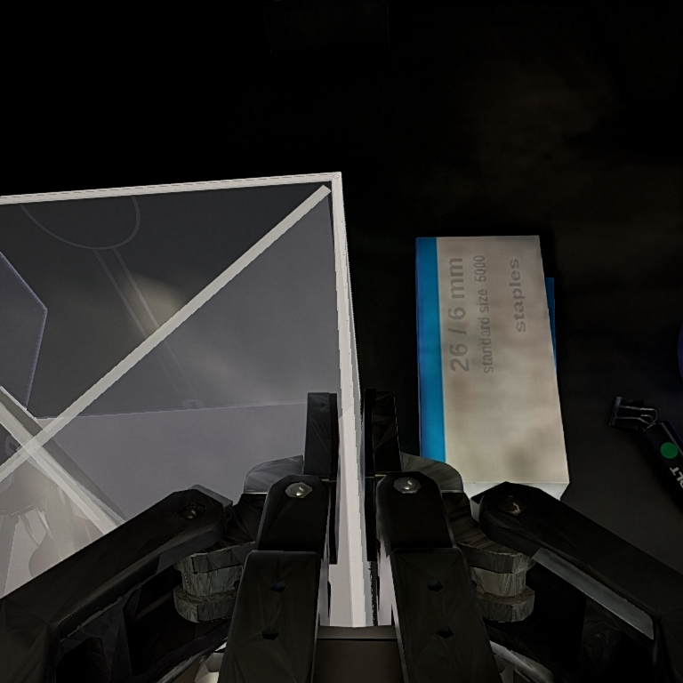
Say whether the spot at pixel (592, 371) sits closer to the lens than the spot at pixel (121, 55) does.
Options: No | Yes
Yes

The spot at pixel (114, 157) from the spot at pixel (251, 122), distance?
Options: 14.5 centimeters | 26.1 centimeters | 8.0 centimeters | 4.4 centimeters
8.0 centimeters

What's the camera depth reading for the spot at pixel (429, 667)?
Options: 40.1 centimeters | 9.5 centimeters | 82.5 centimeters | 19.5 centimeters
9.5 centimeters

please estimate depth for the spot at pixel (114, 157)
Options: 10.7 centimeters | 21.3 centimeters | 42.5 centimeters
42.5 centimeters

